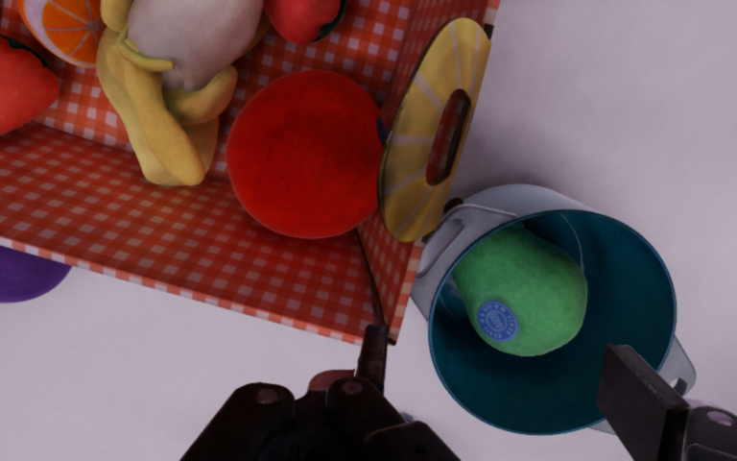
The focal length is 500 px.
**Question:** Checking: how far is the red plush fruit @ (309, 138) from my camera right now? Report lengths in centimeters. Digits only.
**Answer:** 21.0

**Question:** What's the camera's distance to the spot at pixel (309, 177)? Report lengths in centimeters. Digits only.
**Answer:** 21.0

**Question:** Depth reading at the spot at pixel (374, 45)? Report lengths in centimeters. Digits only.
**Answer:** 26.5

